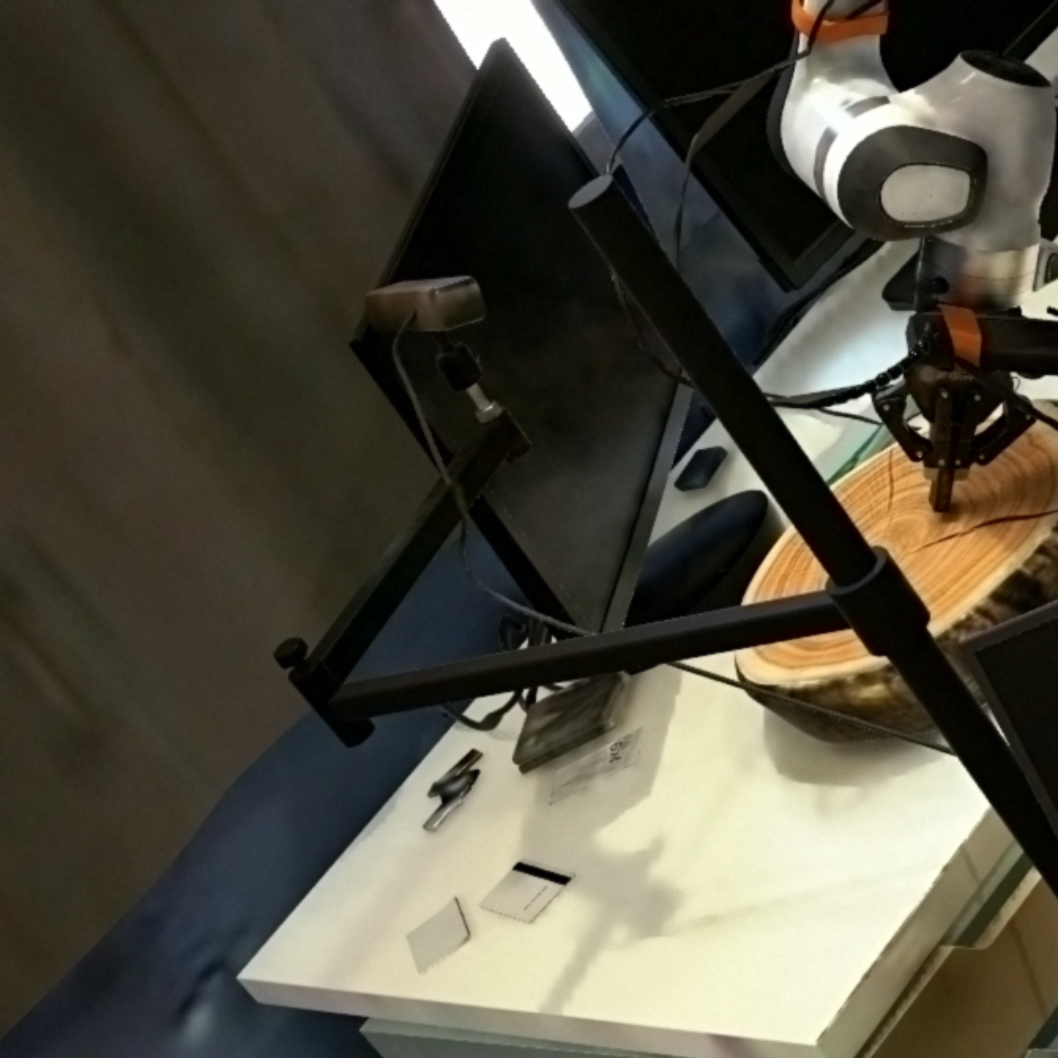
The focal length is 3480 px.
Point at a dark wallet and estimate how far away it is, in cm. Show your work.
Pixel: (568, 711)
Opposite edges: (515, 745), (627, 689)
Span in the image = sqrt((627 - 515)^2 + (745 - 689)^2) = 125 px
True span: about 10.4 cm
Distance from the camera = focal length * true span / span in the image = 3480 * 10.4 / 125 = 289.5 cm
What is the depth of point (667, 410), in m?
3.02
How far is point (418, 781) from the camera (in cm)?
300.8
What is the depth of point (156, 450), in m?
2.80
